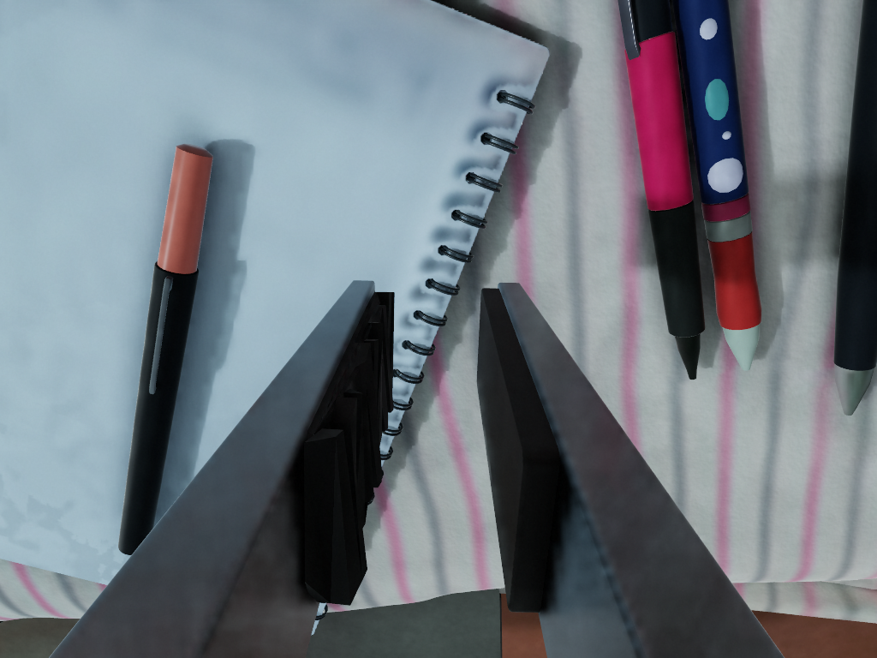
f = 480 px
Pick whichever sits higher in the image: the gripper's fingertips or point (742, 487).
the gripper's fingertips
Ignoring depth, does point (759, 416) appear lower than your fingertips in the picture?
yes
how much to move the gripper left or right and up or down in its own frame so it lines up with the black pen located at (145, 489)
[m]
0.091 metres to the left / 0.068 metres down
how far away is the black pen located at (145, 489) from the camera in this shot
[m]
0.148 metres
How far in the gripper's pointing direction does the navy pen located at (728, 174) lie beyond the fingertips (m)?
0.041 metres
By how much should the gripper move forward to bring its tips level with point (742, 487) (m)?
0.053 metres
